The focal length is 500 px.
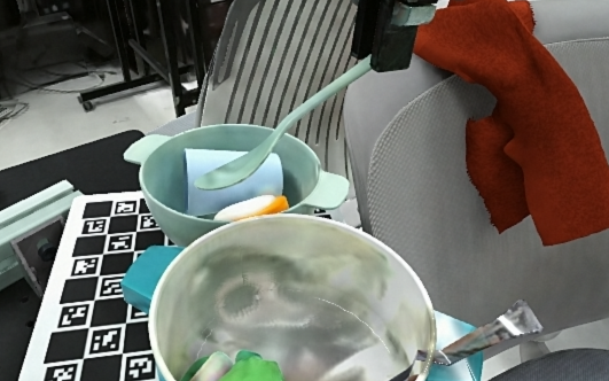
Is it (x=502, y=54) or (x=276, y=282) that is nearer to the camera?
(x=276, y=282)

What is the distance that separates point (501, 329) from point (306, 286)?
0.130 metres

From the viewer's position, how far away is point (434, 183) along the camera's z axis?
433mm

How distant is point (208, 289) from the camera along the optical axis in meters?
0.276

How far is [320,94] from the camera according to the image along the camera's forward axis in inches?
10.26

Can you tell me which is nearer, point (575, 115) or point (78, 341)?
point (78, 341)

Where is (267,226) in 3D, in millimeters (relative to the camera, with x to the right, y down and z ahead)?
(-21, 19, 279)

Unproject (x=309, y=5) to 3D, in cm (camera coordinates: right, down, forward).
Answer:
(0.4, -19.3, 50.4)

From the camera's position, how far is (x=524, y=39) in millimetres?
393

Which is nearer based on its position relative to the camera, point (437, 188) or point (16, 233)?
point (16, 233)

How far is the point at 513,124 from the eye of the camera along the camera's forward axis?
0.423 metres

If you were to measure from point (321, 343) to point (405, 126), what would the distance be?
193 millimetres

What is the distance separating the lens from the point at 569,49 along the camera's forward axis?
50.2 cm

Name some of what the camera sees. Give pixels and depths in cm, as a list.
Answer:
- light green spoon (258,155): 26.4 cm
- red towel (547,141): 40.9 cm
- grey utensil (497,333): 19.8 cm

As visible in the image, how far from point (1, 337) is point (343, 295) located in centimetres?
23.3

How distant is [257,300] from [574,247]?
425mm

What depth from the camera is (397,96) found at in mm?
401

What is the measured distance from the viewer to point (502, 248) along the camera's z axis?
0.524 meters
